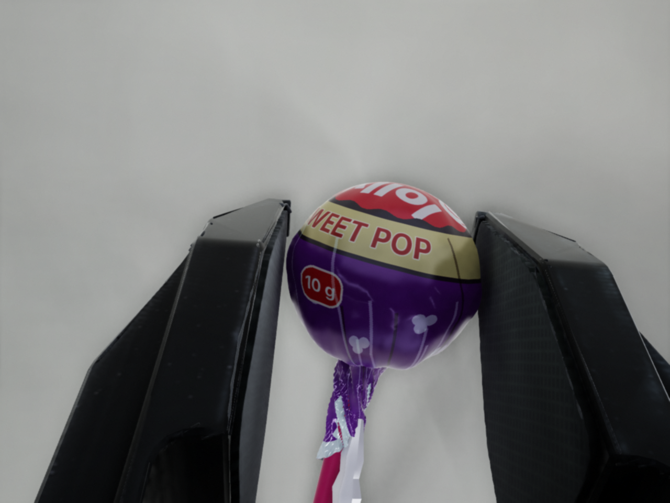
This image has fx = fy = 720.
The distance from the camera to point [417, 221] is 3.5 inches.
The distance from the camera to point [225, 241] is 3.0 inches.
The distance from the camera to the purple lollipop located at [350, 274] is 3.4 inches.
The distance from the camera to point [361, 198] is 3.6 inches.
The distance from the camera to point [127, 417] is 2.5 inches.
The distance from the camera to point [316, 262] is 3.5 inches.
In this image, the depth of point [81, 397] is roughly 2.6 inches.
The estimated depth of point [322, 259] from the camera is 3.5 inches.
